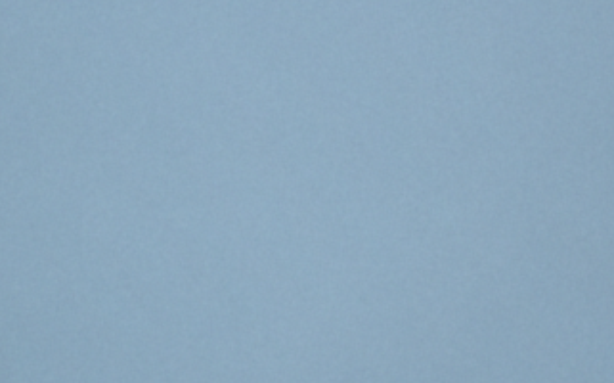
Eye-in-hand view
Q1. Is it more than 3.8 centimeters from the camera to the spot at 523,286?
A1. Yes.

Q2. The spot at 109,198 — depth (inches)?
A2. 3.4 inches from the camera.

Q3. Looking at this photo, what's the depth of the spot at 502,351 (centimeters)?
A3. Somewhere near 9.3 centimeters.

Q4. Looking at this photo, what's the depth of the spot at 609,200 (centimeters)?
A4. Its depth is about 9.0 centimeters.

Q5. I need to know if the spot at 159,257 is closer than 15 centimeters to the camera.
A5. Yes.

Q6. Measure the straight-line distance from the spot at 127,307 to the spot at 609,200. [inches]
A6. approx 1.3 inches

